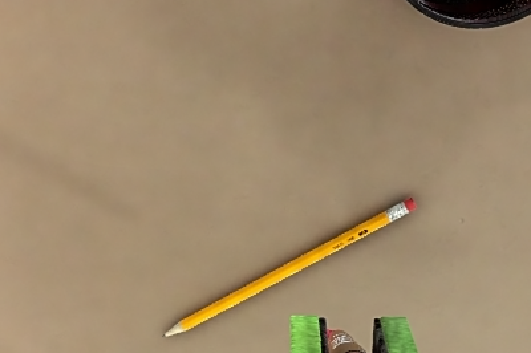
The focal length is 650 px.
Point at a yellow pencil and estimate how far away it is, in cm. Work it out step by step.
Location: (405, 205)
Opposite edges: (163, 337), (413, 202)
Size in the image = sqrt((413 - 163)**2 + (337 - 202)**2) = 284 px
True size ~ 18.1 cm
Depth = focal length * true size / size in the image = 650 * 18.1 / 284 = 41.4 cm
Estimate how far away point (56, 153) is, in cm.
36.9
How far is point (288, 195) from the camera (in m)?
0.383
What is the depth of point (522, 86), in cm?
35.4
